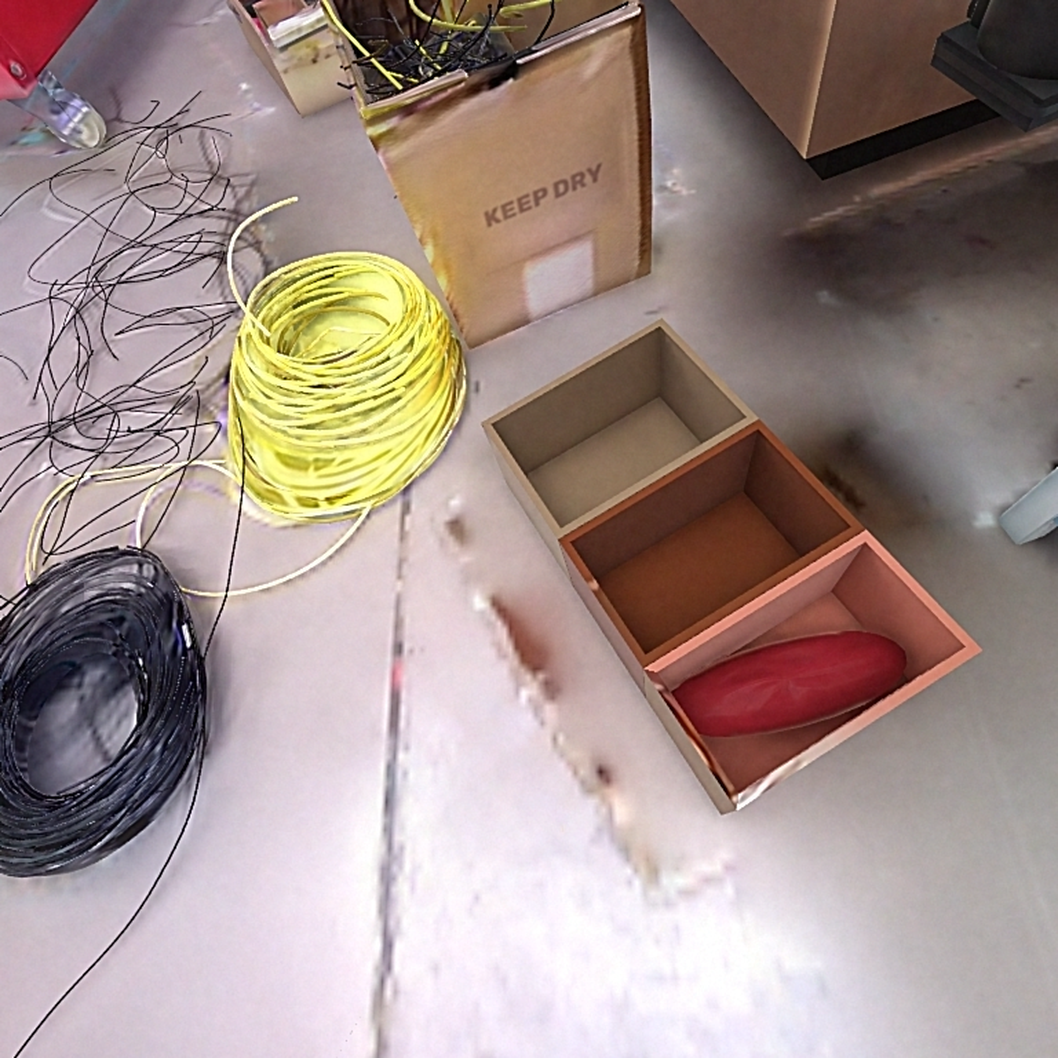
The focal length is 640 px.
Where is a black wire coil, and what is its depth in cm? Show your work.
Pixel: (37, 649)
Endpoints: (106, 548), (106, 856)
Apparent size = 856 - 548 = 308 px
Actual size ≈ 26.0 cm
Depth = focal length * actual size / apparent size = 640 * 26.0 / 308 = 54.0 cm
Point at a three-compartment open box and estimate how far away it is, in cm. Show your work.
Pixel: (723, 577)
Endpoints: (603, 351), (852, 734)
Apparent size = sqrt((852 - 603)^2 + (734 - 351)^2) = 457 px
Actual size ≈ 33.9 cm
Depth = focal length * actual size / apparent size = 640 * 33.9 / 457 = 47.5 cm
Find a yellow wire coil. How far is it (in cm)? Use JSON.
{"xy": [321, 433], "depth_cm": 58.0}
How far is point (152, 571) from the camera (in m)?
0.563
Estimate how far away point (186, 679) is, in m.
0.508
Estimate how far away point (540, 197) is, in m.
0.544
